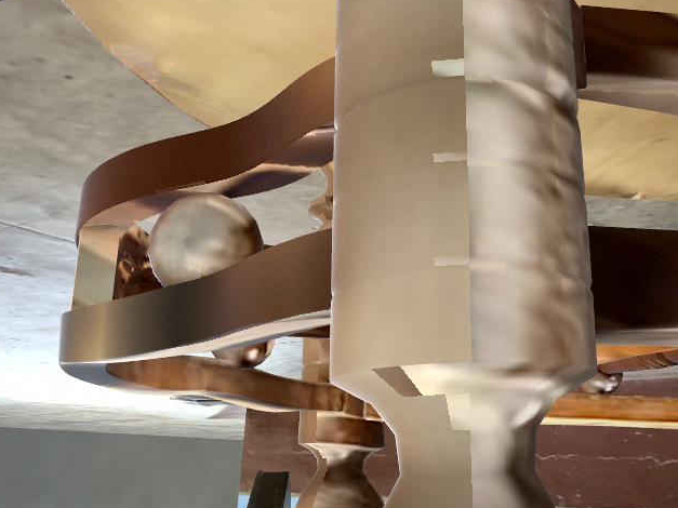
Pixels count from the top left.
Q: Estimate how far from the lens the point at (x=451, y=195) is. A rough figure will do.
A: About 15 cm
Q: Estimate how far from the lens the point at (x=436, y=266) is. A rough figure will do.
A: About 15 cm
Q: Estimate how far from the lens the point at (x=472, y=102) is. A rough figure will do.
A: About 16 cm
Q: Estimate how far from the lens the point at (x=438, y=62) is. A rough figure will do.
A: About 16 cm
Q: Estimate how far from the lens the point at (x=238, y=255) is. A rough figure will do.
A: About 29 cm
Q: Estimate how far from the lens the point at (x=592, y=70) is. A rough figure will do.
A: About 21 cm
